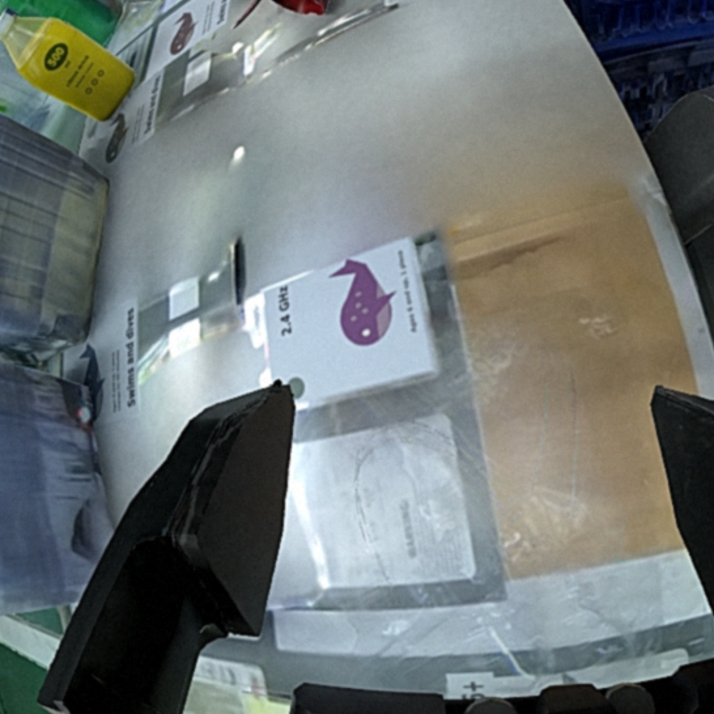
Operator: How far must I push the gripper forward so the fingertips line up with the surface at (462, 319)?
Robot: approximately 14.8 cm
Operator: How far forward until the jaws are level with the surface at (301, 173)?
Robot: approximately 25.2 cm
Operator: Which horizontal and vertical shift centers the end effector on the surface at (301, 173)?
Robot: left: 10.3 cm, up: 1.1 cm
Operator: Fingertips to the surface at (542, 56), what's the distance?
Robot: approximately 27.0 cm
